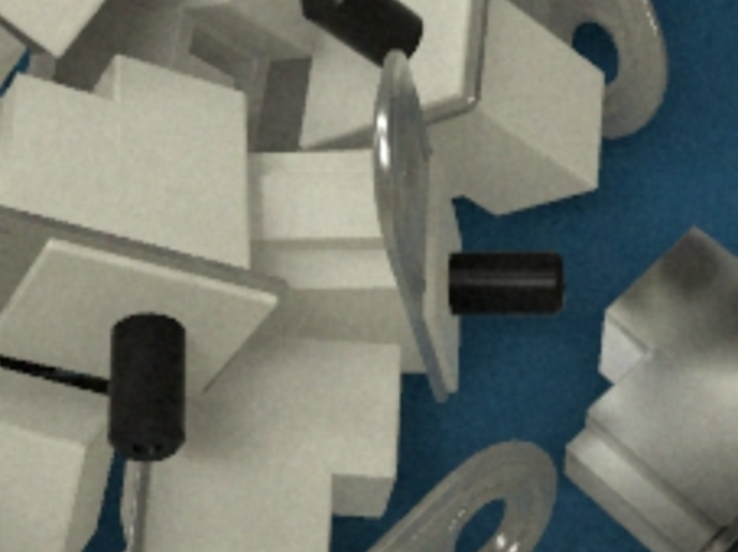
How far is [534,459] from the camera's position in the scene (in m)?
0.142

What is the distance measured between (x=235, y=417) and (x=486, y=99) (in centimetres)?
3.4

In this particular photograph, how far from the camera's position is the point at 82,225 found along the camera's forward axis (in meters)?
0.125

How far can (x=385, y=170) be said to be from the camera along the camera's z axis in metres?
0.121

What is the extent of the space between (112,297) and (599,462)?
4.4 cm

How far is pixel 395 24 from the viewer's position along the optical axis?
142 mm

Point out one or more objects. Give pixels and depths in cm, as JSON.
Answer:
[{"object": "white block", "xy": [713, 478], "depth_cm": 13.8}]

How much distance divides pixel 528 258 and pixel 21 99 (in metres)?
0.047

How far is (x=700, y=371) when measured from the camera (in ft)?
0.466

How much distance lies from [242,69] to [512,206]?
0.094ft

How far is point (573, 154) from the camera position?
0.152 metres

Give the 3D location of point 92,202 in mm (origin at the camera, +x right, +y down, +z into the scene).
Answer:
(-21, -6, 126)

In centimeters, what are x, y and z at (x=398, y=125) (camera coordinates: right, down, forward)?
(0.2, -1.1, 12.3)

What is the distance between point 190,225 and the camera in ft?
0.427

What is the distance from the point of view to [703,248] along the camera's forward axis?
0.147m
